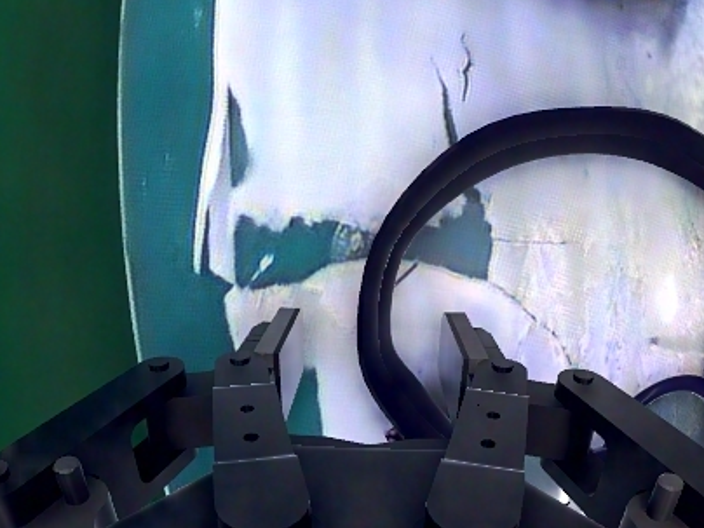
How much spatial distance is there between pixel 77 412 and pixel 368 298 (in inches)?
3.53

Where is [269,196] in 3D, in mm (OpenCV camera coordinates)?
(-27, -22, 162)

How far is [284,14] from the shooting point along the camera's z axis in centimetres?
15.4

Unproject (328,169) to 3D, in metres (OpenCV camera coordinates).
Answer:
(-0.008, -0.031, 0.160)

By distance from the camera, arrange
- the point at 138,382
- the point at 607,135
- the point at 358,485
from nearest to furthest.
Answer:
the point at 358,485
the point at 138,382
the point at 607,135

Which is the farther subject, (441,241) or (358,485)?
(441,241)

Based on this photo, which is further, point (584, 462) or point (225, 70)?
point (225, 70)

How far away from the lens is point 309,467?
0.249 ft

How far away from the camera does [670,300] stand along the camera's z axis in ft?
0.536

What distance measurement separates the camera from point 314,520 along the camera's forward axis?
63 millimetres

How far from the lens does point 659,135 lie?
0.144m

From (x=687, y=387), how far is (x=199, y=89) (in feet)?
0.696

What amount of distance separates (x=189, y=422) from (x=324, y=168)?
91 mm

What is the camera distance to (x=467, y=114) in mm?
157

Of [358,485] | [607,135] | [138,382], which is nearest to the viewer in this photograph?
[358,485]

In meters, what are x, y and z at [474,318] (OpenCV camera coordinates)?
(0.042, 0.018, 0.165)

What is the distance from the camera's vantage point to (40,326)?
170mm

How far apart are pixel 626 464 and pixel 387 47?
140 millimetres

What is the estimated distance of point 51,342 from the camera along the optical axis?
17.0cm

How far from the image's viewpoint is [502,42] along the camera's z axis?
15.4 centimetres

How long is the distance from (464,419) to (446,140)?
0.104 metres

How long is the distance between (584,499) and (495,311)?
8.2cm

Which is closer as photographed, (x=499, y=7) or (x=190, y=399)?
(x=190, y=399)
